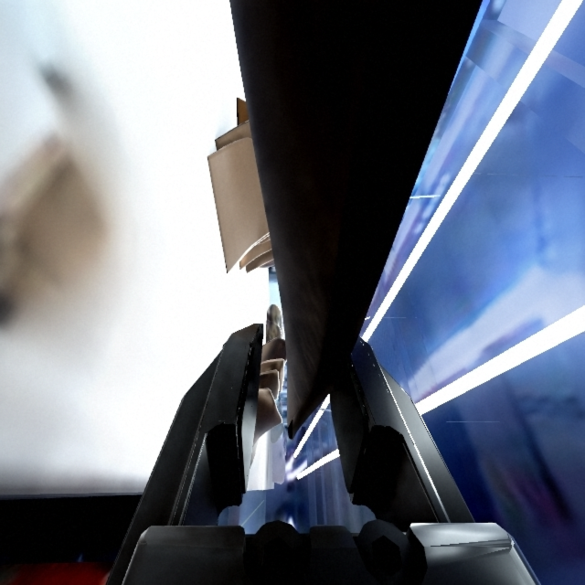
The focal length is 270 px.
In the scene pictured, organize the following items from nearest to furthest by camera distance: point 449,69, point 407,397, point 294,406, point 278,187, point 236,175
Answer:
point 449,69 → point 278,187 → point 407,397 → point 294,406 → point 236,175

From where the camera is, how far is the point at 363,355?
0.237 ft

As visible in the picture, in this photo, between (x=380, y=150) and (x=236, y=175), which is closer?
(x=380, y=150)

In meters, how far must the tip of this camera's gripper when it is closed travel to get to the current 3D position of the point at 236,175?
0.731

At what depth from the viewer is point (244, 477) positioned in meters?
0.062

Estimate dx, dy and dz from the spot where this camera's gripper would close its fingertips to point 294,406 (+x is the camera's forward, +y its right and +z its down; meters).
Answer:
(0.036, 0.001, 0.045)

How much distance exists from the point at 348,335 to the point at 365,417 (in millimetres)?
19

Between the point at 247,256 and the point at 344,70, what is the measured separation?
44.15 inches

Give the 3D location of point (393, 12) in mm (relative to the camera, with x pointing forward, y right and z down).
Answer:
(21, 8, -22)

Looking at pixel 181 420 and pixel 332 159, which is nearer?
pixel 332 159

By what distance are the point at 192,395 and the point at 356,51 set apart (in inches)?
2.73

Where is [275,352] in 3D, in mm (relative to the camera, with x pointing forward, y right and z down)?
(1283, -79, 280)

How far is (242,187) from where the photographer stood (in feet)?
2.541

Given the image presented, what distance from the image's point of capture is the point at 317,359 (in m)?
0.066

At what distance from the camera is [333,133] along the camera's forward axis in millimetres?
25

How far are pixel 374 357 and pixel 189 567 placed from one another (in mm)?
58

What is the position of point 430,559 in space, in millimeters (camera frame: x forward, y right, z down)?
(23, 12, 23)

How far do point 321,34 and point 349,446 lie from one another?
0.074 metres

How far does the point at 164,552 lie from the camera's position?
0.076 ft

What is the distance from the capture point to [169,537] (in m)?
0.025

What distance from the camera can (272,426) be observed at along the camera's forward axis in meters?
1.160

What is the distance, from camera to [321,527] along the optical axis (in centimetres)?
2.7

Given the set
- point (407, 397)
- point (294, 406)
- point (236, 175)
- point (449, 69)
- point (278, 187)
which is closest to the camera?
point (449, 69)

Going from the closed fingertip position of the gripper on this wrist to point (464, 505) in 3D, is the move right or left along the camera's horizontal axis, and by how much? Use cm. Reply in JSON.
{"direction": "right", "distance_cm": 3.0}

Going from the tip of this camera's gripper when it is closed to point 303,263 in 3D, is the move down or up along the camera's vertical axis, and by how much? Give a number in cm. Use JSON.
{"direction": "up", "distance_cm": 1.9}

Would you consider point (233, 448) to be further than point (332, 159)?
Yes
